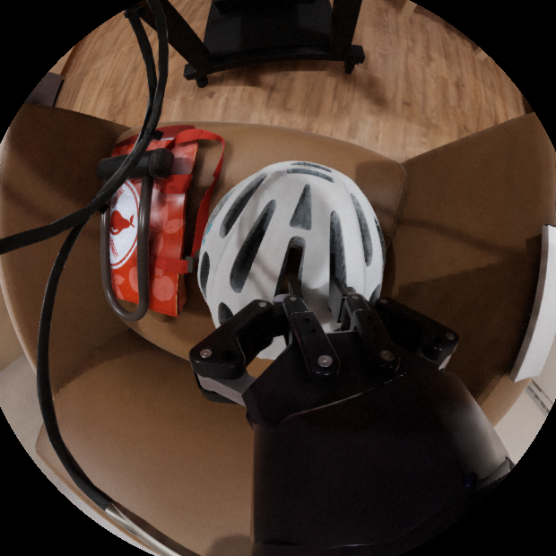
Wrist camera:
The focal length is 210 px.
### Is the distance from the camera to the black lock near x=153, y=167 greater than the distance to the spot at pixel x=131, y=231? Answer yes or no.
No.

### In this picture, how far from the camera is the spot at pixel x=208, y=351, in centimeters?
7.9 cm, roughly.

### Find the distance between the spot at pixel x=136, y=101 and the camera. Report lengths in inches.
I'd say 24.1 in.

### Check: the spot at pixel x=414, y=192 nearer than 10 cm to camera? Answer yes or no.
No.

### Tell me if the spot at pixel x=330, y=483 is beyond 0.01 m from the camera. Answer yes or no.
Yes.

